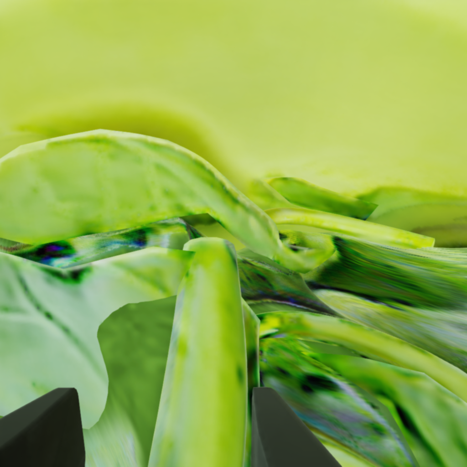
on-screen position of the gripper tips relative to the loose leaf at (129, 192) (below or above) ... below
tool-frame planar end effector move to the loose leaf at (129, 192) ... 16 mm to the left; 19 mm up
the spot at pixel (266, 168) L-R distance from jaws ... 24 mm to the right
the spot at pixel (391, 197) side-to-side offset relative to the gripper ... 75 mm to the right
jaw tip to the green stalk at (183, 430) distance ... 10 mm
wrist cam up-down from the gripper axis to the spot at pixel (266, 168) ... 3 mm up
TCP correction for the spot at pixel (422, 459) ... 45 mm to the right; 21 mm down
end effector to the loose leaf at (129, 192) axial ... 62 mm
